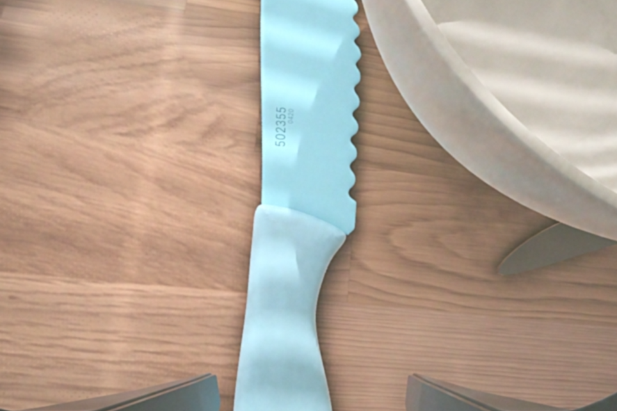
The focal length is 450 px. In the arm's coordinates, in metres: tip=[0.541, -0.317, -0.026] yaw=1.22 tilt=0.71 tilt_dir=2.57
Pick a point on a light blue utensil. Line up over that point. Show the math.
Light blue utensil: pixel (277, 365)
Going straight down, the gripper lands at: (303, 378)
Gap right in the image ≈ -0.009 m
Gap up in the image ≈ 0.004 m
Image right, in the arm's axes = (cos(yaw), sin(yaw)) = (cos(1.22), sin(1.22)) = (0.344, 0.939)
Image up, in the arm's axes = (-sin(yaw), cos(yaw)) = (-0.939, 0.344)
Move = gap right × image right + gap up × image up = -0.009 × (0.344, 0.939) + 0.004 × (-0.939, 0.344) = (-0.007, -0.007) m
New position = tip + move = (0.541, -0.317) + (-0.007, -0.007) = (0.534, -0.324) m
Distance to move = √((-0.007)² + (-0.007)²) = 0.010 m
Lined up to begin with (within 0.02 m)? 0.010 < 0.02, so yes
